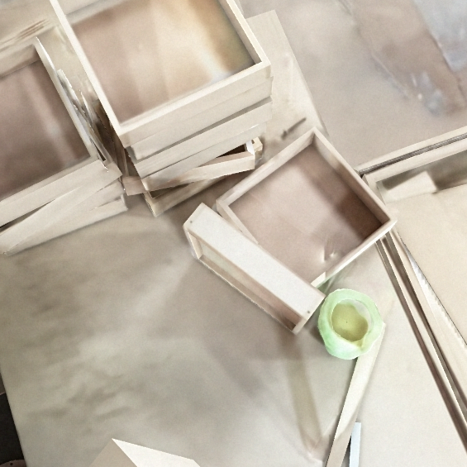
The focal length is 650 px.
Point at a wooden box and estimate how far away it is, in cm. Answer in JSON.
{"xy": [231, 250], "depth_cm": 83.0}
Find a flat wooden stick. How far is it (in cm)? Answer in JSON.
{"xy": [345, 424], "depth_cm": 96.6}
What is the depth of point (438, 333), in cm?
101.3
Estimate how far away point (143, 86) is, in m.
0.794
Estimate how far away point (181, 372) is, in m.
0.988
